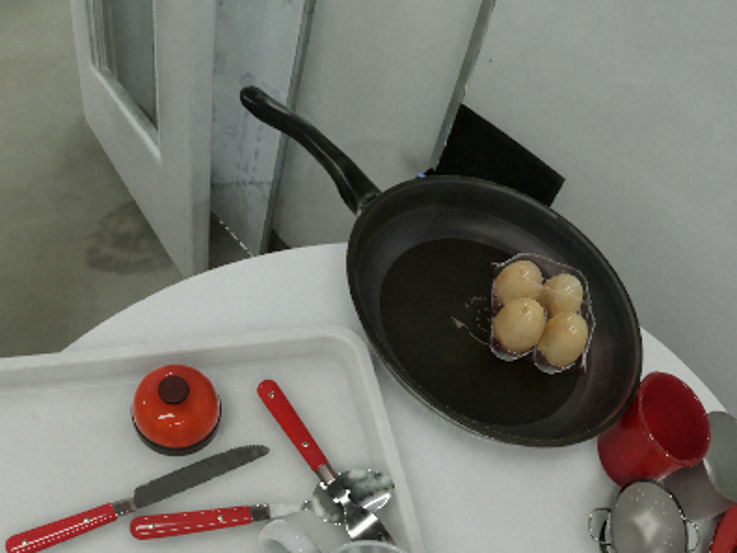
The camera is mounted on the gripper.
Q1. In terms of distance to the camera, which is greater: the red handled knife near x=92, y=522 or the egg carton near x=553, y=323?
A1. the egg carton

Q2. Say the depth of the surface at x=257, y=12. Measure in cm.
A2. 102.7 centimetres

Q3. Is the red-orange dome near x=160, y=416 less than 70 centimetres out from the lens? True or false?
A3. true

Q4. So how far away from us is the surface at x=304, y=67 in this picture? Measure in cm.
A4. 104.7 centimetres

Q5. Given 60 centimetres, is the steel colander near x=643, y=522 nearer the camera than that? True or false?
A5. true

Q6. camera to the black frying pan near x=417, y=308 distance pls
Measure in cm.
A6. 52.0 centimetres

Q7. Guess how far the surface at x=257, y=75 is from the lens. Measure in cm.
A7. 111.9 centimetres

